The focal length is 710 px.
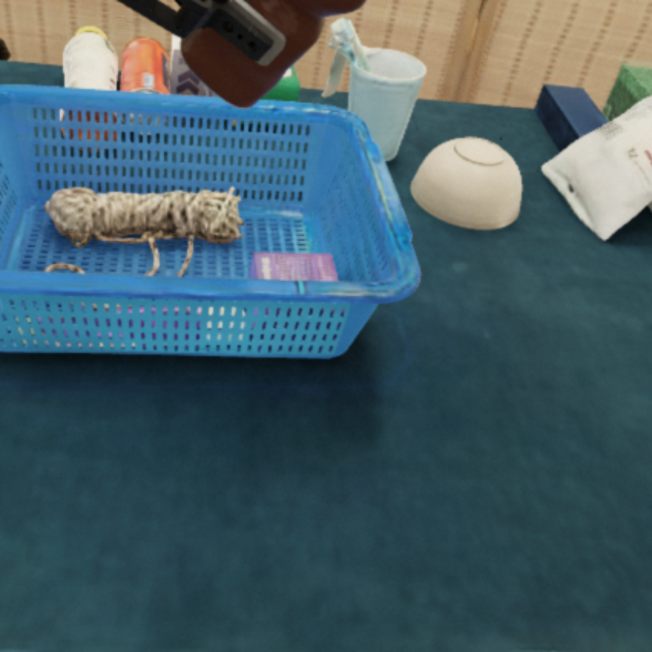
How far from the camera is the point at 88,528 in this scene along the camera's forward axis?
42.7 cm

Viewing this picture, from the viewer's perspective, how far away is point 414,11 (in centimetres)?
134.5

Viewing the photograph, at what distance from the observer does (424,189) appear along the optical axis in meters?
0.734

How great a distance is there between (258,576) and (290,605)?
0.025m

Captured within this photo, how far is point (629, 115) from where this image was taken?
0.764 m

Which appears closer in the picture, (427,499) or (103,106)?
(427,499)

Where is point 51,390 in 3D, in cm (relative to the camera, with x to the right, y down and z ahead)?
(-19.4, 4.5, 49.5)

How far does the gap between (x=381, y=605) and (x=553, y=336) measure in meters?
0.297

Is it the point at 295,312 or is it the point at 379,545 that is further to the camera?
the point at 295,312

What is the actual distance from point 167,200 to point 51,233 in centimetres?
10.8

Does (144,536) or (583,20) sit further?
(583,20)

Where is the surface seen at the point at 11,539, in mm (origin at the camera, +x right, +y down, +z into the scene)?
(-184, 125, 414)

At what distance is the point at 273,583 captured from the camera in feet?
1.387

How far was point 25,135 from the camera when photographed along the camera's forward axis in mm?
608

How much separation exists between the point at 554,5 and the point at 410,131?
0.659m

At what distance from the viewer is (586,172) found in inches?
30.18

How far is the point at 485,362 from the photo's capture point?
586 mm
